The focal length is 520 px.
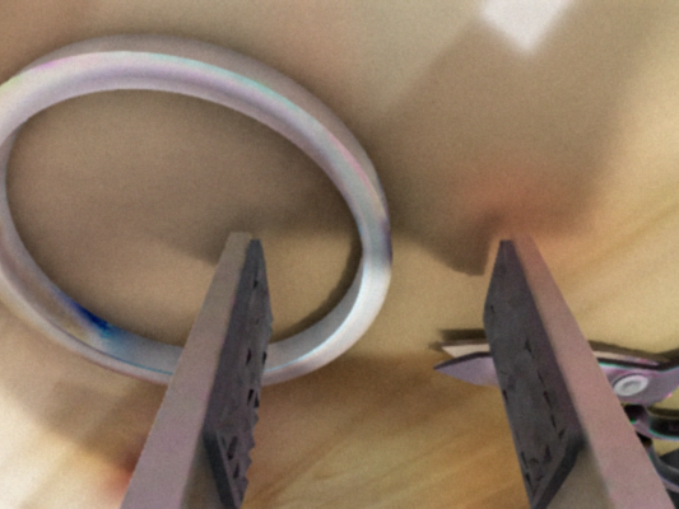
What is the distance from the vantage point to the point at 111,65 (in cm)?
8.6

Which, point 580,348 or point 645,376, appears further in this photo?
point 645,376

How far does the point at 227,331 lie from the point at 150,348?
2.63 inches

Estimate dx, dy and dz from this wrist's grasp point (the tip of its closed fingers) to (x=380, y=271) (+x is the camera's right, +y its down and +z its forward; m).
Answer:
(0.001, -0.002, 0.003)

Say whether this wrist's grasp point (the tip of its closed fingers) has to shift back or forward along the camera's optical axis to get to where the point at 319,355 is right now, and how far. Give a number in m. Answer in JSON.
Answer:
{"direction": "forward", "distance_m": 0.022}

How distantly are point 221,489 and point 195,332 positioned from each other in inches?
0.95

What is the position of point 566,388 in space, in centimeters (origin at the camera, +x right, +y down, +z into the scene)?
(3.3, 2.0, 7.5)

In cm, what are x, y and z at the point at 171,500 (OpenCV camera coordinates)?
(-2.0, 3.0, 6.3)

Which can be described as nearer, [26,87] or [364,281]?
[26,87]

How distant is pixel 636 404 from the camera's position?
0.15m

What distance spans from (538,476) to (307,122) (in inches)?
2.74

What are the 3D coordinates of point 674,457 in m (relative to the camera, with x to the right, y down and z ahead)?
(0.426, 0.258, 0.648)

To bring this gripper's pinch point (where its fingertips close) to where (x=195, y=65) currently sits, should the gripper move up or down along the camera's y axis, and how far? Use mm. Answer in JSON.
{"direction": "up", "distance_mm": 37}

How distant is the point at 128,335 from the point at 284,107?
0.275 feet

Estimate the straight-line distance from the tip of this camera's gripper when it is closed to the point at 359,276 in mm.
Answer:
10

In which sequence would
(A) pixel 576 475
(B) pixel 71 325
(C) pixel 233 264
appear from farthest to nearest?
(B) pixel 71 325
(C) pixel 233 264
(A) pixel 576 475

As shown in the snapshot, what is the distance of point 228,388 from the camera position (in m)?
0.08

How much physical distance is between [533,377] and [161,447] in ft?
0.19

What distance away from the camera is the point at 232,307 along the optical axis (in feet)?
0.29

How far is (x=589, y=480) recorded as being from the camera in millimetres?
68

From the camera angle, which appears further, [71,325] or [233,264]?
[71,325]

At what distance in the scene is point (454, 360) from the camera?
13.9 centimetres

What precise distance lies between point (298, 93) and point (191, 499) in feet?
0.22

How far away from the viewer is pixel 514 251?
0.327 ft

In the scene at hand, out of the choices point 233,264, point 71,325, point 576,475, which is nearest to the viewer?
point 576,475

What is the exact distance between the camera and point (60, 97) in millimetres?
90

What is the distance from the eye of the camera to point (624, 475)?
0.06 metres
